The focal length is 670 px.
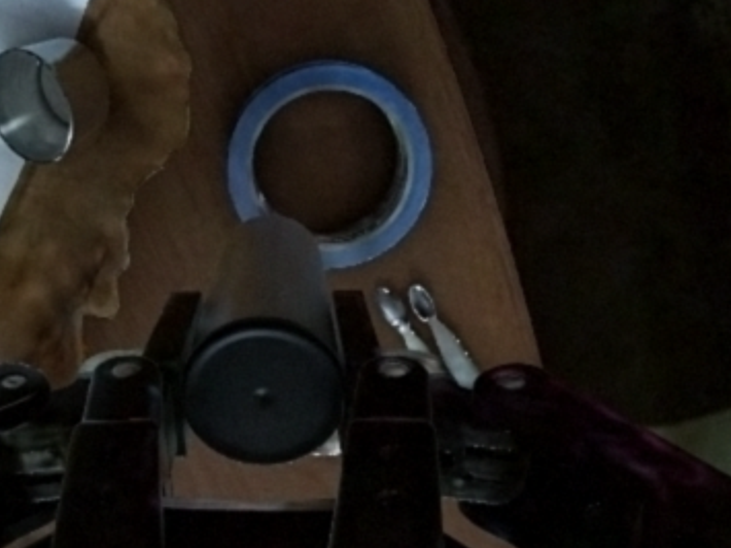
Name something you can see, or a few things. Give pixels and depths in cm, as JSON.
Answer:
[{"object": "small grey cylinder", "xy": [276, 373], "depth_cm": 12.2}]

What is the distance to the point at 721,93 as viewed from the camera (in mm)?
774

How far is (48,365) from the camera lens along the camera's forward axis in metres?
0.30

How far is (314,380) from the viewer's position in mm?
123

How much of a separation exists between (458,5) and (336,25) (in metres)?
0.44

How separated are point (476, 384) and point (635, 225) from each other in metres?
0.79

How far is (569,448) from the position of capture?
0.09m

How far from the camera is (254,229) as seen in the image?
0.588 feet

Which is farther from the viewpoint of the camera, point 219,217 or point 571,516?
point 219,217

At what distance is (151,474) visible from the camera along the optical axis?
0.07 meters

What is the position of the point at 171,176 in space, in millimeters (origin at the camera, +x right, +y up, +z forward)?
(-94, 47, 313)

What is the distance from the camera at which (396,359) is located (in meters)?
0.11

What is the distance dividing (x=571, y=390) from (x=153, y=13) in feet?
0.71

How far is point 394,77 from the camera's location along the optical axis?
1.024ft

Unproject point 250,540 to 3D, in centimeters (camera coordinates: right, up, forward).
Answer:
(-1.3, -3.1, 7.3)

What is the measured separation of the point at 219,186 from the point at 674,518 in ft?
0.91

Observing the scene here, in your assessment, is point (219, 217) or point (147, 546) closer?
point (147, 546)
